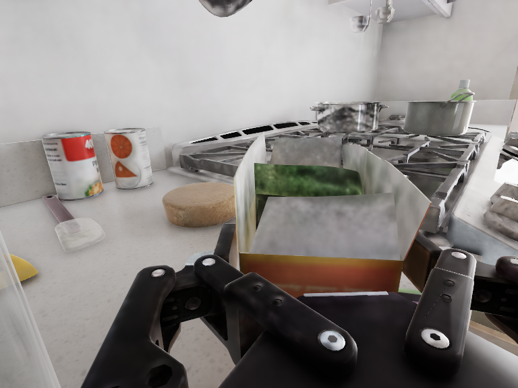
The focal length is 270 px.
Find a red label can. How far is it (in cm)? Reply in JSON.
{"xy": [66, 164], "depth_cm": 46.8}
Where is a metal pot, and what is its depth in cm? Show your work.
Location: (423, 117)
Edges: (439, 100), (439, 135)
Size in pixels = 135 - 100 = 35 px
Physical size ≈ 9.6 cm
Distance from the camera = focal length × physical size / size in pixels = 270 × 9.6 / 35 = 74.1 cm
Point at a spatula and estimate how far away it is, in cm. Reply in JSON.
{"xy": [74, 232], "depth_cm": 35.7}
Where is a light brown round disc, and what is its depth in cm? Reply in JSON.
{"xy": [221, 207], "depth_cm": 37.6}
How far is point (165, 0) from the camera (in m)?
0.624
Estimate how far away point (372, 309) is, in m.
0.085
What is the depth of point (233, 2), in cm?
40.1
